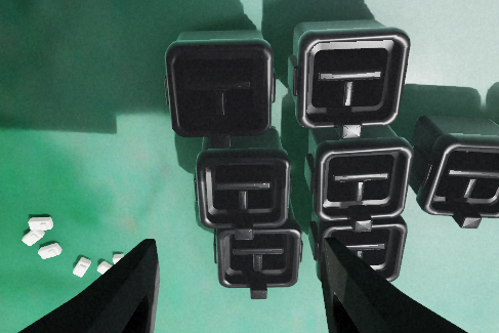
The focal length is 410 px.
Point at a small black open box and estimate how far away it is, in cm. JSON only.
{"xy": [234, 102], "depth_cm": 13.4}
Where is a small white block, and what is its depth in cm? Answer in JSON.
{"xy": [33, 222], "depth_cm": 16.5}
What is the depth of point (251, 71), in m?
0.13
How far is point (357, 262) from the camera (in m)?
0.09
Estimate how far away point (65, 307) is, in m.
0.07
